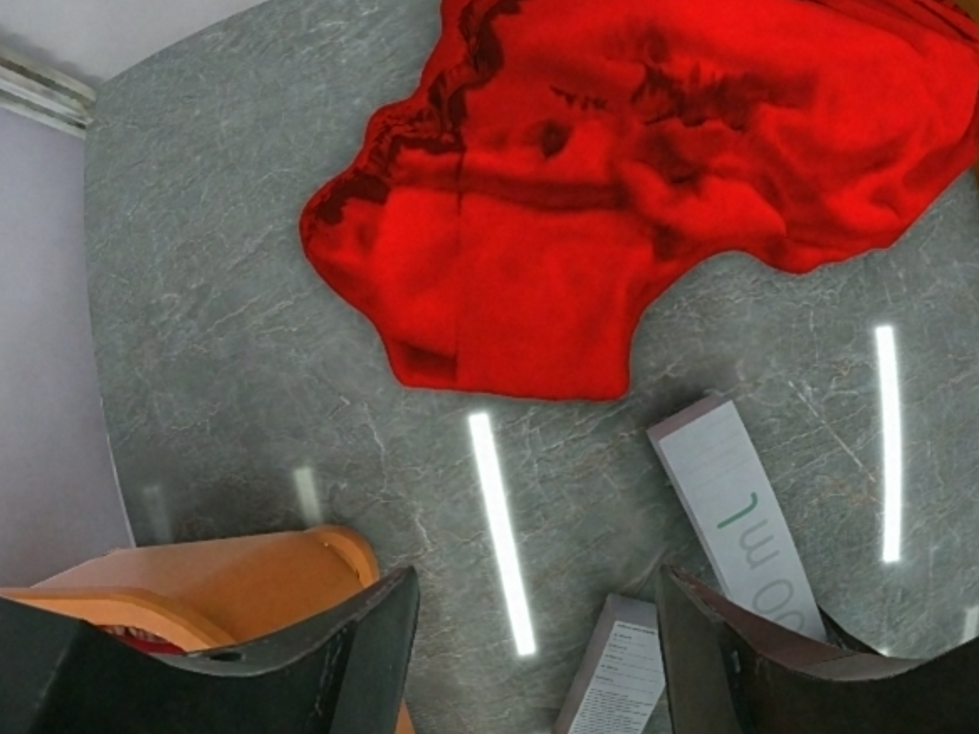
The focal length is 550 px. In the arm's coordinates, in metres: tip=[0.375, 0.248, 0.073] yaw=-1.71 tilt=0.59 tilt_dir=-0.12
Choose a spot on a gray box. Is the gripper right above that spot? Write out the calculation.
Gray box: pixel (605, 689)
Going straight down, the gripper lands at: (540, 446)
Error right in the image ≈ 0.038 m
Error up in the image ≈ -0.134 m
Image right, in the arm's axes = (cos(yaw), sin(yaw)) = (cos(-1.71), sin(-1.71)) = (-0.139, -0.990)
Image up, in the arm's axes = (-sin(yaw), cos(yaw)) = (0.990, -0.139)
Move = error right · image right + error up · image up = 0.038 · (-0.139, -0.990) + (-0.134) · (0.990, -0.139) = (-0.138, -0.019) m
New position = tip + move = (0.375, 0.248) + (-0.138, -0.019) = (0.237, 0.229) m
Length of the move = √((-0.138)² + (-0.019)²) = 0.139 m
Lined up (within 0.02 m)? 0.139 ≥ 0.02, so no
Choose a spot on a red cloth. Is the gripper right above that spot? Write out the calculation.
Red cloth: pixel (632, 106)
Going straight down, the gripper lands at: (540, 446)
Error right in the image ≈ 0.044 m
Error up in the image ≈ 0.163 m
Image right, in the arm's axes = (cos(yaw), sin(yaw)) = (cos(-1.71), sin(-1.71)) = (-0.139, -0.990)
Image up, in the arm's axes = (-sin(yaw), cos(yaw)) = (0.990, -0.139)
Move = error right · image right + error up · image up = 0.044 · (-0.139, -0.990) + 0.163 · (0.990, -0.139) = (0.155, -0.066) m
New position = tip + move = (0.375, 0.248) + (0.155, -0.066) = (0.530, 0.182) m
Length of the move = √(0.155² + (-0.066)²) = 0.168 m
Lined up (within 0.02 m)? 0.168 ≥ 0.02, so no
